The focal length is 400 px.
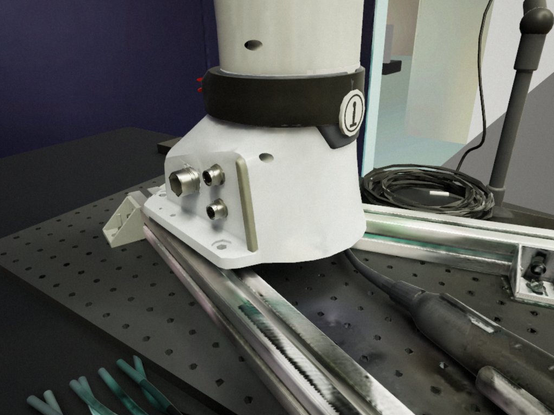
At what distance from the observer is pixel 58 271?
15.85 inches

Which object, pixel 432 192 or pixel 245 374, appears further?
pixel 432 192

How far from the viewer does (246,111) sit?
0.931 feet

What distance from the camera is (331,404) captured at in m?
0.22

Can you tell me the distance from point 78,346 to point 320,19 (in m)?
0.31

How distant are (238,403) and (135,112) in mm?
1109

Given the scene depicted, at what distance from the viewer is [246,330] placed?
27.9cm

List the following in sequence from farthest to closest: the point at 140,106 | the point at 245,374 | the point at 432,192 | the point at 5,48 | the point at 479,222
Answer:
the point at 140,106, the point at 5,48, the point at 432,192, the point at 479,222, the point at 245,374

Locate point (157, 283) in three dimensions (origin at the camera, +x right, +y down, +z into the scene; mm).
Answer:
(-114, 73, 383)

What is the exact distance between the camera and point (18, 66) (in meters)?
0.96

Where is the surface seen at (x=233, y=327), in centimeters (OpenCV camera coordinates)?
(-3.4, 9.2, 30.8)

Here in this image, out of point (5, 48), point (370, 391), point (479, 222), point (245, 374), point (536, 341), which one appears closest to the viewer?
point (370, 391)

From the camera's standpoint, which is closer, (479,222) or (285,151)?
(285,151)

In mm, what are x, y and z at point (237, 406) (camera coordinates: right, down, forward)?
(-26, 130, 263)

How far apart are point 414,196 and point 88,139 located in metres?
0.69

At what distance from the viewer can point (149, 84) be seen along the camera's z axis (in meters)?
1.22

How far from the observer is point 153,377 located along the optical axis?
0.30m

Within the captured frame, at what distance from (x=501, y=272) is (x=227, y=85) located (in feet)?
1.03

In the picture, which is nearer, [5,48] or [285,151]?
[285,151]

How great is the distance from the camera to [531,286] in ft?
1.19

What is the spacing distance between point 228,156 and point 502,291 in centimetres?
27.9

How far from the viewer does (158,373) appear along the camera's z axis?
29.9 centimetres

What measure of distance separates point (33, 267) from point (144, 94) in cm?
91.7
